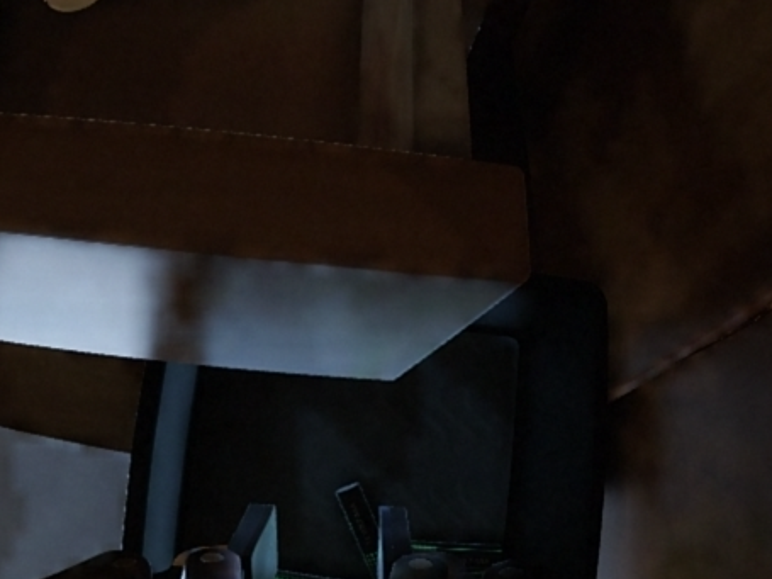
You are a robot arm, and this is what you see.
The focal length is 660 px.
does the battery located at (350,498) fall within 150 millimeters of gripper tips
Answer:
yes
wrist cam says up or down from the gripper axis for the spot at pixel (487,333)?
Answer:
up
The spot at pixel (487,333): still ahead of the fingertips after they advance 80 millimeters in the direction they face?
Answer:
yes
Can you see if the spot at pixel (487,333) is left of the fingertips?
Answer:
no
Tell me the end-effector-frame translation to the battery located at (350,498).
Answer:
5 millimeters right; 18 millimeters down; 80 millimeters forward
